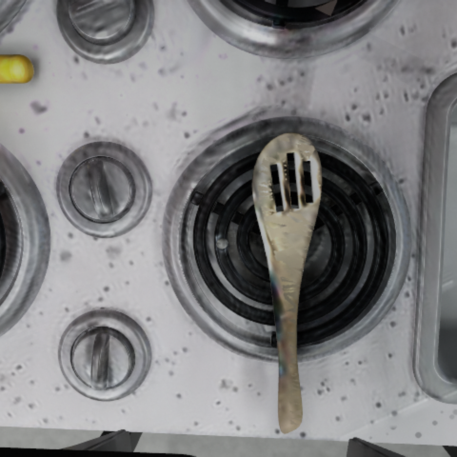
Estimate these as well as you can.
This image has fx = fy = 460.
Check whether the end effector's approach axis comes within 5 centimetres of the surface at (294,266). Yes.
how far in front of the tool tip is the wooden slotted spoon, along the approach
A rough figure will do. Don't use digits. Ten centimetres.
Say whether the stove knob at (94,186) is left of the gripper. Yes.
